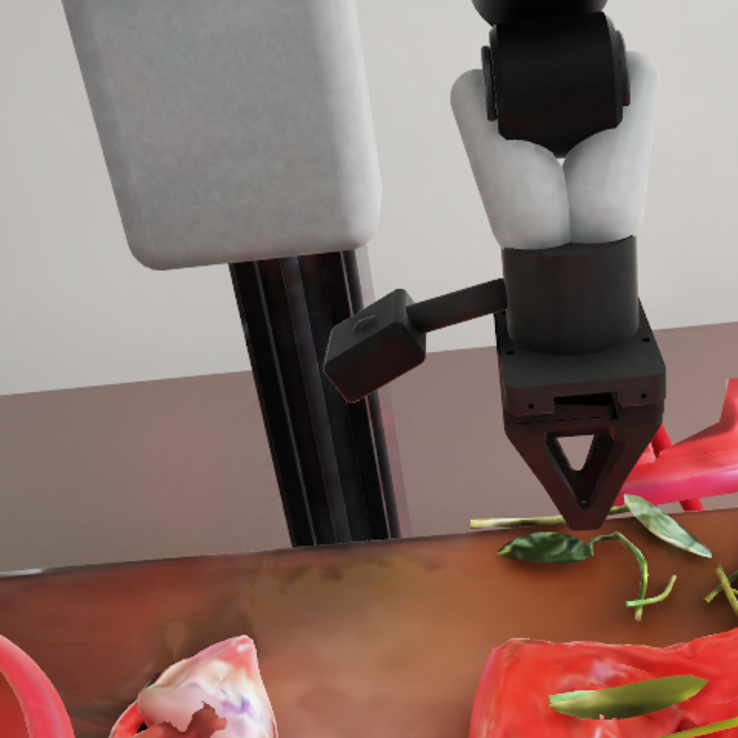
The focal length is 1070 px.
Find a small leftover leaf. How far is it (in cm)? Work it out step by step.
Position in the image: (618, 701)
Edges: (557, 711), (702, 688)
Span in pixels = sqrt((702 - 557)**2 + (711 - 688)**2) = 147 px
True span ~ 6.1 cm
Depth = focal length * true span / span in pixels = 1070 * 6.1 / 147 = 44.4 cm
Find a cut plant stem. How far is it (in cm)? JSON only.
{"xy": [737, 609], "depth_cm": 53.5}
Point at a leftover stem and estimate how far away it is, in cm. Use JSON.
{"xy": [660, 525], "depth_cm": 60.7}
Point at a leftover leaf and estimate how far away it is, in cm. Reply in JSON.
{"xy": [538, 552], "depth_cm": 59.2}
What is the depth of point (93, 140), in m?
2.10
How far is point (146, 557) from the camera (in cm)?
180.4
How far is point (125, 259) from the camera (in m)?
2.22
